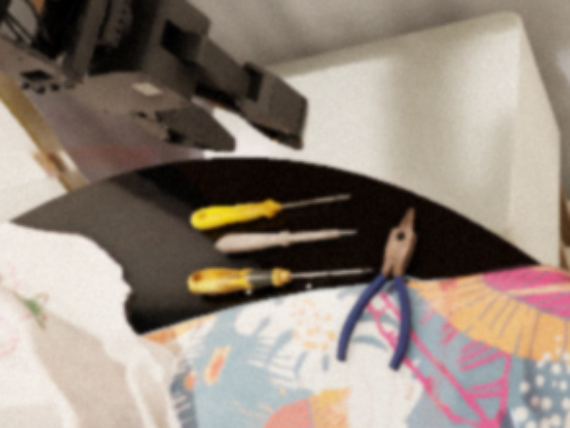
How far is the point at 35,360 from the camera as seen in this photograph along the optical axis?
1.735ft

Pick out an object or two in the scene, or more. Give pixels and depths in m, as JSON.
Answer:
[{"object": "pliers", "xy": [399, 259], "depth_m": 0.530}, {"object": "yellow handled screwdriver", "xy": [218, 214], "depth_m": 0.647}]

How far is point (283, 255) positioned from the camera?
0.601 m

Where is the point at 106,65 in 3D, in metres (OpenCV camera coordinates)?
(-0.100, -0.083, 0.374)

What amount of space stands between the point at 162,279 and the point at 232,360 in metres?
0.132

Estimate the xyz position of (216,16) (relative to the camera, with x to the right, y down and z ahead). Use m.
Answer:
(-0.114, -0.324, 1.115)

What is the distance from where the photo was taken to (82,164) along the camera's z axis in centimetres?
160.8

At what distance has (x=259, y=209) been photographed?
2.061ft

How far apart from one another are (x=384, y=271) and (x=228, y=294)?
0.145m

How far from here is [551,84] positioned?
3.578 ft

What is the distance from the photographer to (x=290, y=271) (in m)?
0.587

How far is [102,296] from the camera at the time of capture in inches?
26.30

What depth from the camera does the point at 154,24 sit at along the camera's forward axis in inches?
14.45

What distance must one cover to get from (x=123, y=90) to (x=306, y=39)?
2.519ft
